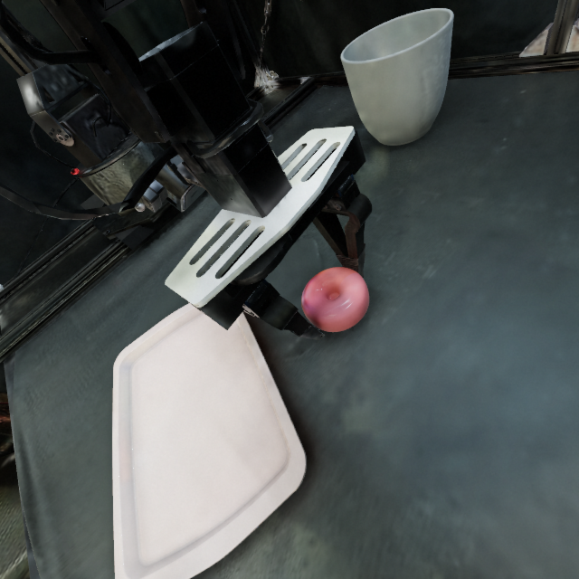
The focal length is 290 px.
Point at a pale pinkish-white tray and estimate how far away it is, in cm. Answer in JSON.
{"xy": [188, 386], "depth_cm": 27.1}
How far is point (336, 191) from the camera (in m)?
0.194
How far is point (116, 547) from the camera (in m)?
0.200
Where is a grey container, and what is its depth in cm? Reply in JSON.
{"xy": [388, 93], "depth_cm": 32.2}
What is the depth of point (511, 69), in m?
0.398
